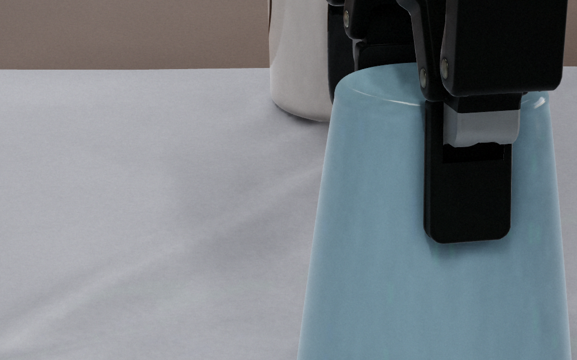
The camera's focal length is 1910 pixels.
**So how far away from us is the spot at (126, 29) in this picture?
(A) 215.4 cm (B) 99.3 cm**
B

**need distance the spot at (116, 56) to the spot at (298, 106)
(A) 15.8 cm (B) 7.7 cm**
A

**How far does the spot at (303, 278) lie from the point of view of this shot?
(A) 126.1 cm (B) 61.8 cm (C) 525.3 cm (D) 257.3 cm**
B

